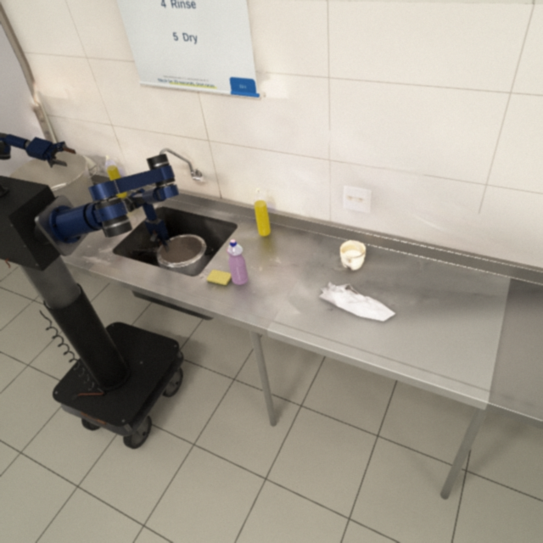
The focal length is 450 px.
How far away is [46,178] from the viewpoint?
2.587 meters

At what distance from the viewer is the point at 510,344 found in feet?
5.121

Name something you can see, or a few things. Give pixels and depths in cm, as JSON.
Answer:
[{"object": "cream tub", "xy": [355, 251], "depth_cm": 193.5}, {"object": "crumpled white bag", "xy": [367, 304], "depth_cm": 170.2}, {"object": "pink-purple liquid bottle", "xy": [237, 262], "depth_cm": 182.1}, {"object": "yellow detergent bottle", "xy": [257, 202], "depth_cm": 199.0}]

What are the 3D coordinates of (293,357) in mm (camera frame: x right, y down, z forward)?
(129, 515, 2697)

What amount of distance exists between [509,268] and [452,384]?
23.10 inches

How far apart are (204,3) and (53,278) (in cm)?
116.3

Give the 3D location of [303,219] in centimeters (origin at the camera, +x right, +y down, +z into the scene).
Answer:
(14.7, -24.2, 208.9)

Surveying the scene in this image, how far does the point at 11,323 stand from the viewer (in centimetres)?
314.6

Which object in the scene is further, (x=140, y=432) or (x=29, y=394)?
(x=29, y=394)

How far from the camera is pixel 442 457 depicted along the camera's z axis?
2190 millimetres

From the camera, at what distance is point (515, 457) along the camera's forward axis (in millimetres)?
2154

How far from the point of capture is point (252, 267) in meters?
1.977

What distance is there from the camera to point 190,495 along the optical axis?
2.188 m

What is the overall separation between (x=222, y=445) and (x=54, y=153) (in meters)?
1.627

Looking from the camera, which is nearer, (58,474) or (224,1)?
(224,1)

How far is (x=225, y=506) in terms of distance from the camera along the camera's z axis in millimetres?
2132

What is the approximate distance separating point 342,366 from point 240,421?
2.154 feet

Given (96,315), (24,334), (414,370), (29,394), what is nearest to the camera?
(414,370)
